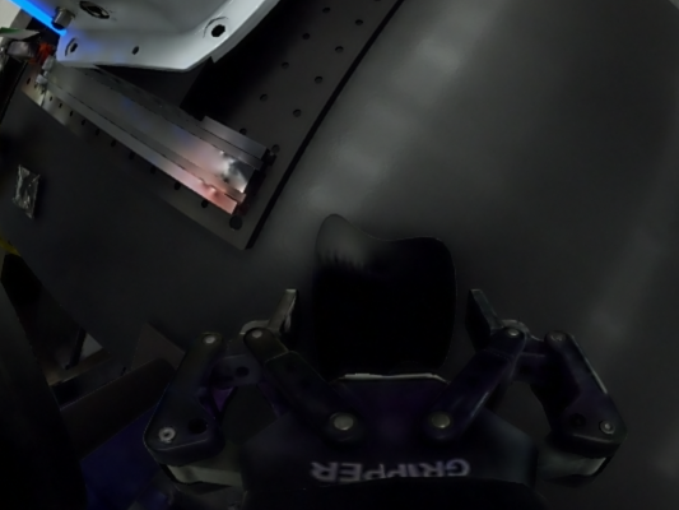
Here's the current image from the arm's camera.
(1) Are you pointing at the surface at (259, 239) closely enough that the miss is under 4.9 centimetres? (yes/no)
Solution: no
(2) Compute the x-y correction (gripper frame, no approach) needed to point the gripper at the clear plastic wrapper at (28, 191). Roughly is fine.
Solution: 34 centimetres to the left, 6 centimetres up
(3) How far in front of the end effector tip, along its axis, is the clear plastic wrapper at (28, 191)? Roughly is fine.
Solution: 4 centimetres
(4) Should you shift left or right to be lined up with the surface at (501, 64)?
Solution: right
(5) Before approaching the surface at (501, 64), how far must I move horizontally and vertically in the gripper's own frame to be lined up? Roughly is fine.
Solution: 8 centimetres to the right, 14 centimetres up
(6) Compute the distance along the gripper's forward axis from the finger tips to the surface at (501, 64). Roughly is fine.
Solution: 7 centimetres
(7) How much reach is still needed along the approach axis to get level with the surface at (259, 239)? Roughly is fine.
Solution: 3 centimetres
